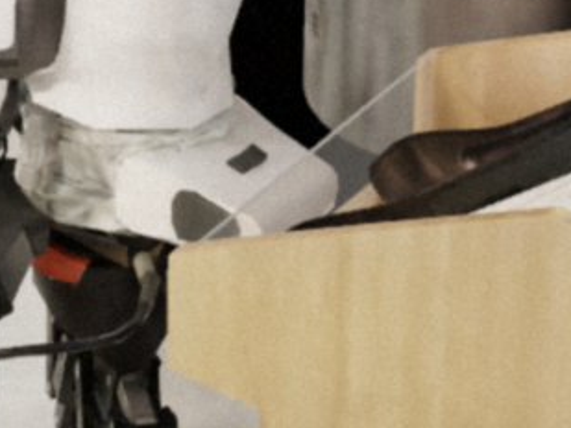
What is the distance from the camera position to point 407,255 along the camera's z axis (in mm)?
1632

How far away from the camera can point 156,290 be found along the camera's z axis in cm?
190.7

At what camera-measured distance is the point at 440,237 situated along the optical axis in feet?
5.307

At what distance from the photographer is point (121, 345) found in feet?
6.404

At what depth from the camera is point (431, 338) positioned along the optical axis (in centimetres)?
164.4

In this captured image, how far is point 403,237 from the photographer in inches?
64.11

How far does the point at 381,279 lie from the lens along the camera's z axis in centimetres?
164.5

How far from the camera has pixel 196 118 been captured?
1.907m

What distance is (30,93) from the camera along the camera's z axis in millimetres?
1916
